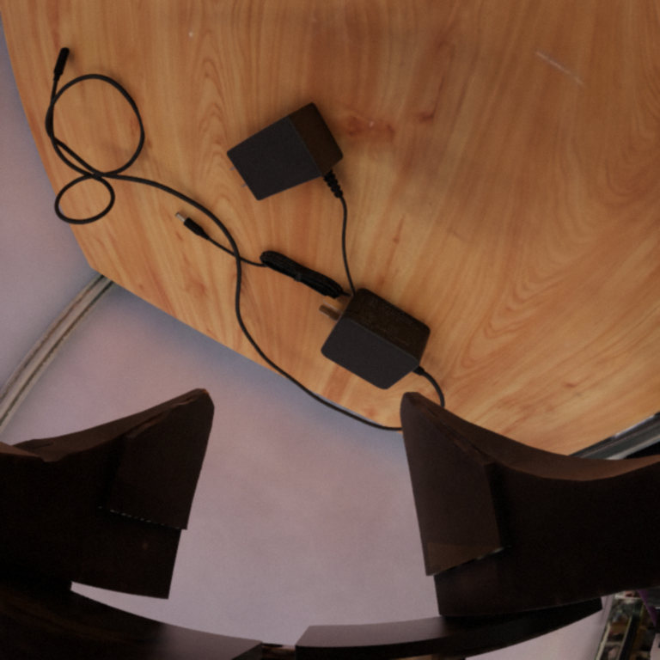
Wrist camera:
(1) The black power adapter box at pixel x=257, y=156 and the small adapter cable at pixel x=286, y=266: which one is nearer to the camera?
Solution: the black power adapter box
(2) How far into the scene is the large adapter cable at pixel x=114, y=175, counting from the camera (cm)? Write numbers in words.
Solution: twenty-one centimetres
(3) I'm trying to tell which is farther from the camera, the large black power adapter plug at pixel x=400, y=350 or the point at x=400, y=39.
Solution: the large black power adapter plug at pixel x=400, y=350
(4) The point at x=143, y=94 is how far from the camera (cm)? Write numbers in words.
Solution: seventeen centimetres
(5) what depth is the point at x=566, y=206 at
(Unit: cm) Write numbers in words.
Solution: thirteen centimetres
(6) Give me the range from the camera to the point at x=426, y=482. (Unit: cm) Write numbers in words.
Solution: nine centimetres
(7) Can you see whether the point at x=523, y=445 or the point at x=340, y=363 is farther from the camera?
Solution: the point at x=340, y=363
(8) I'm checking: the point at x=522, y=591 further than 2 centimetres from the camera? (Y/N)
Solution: Y
